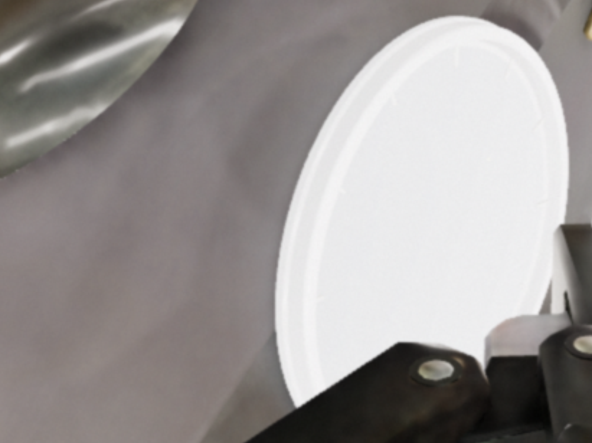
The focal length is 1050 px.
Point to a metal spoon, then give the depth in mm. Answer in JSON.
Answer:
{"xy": [6, 65], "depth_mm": 175}

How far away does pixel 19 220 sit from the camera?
0.187 m

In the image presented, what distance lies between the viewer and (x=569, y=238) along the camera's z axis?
0.500 ft

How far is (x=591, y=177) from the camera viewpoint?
0.344m

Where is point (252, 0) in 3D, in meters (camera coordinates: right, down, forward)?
(-0.008, -0.044, 0.214)

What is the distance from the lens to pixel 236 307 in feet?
0.759

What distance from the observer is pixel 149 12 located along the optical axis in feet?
0.590

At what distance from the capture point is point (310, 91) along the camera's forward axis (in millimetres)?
232

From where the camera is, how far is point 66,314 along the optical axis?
19.9 cm

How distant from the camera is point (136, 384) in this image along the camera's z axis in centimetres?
21.5
